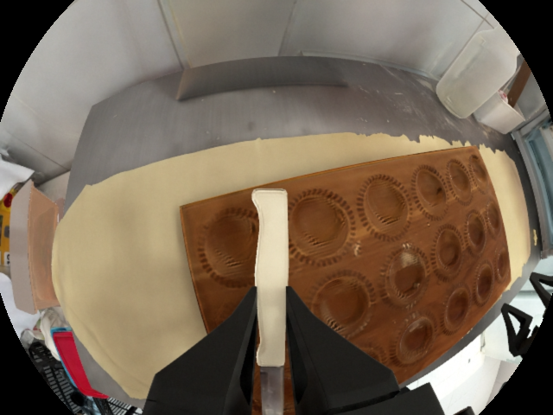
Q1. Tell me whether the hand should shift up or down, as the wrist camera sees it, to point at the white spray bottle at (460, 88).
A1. up

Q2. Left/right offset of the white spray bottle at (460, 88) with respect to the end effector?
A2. 29.6 cm right

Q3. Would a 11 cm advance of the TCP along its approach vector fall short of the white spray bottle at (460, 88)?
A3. yes

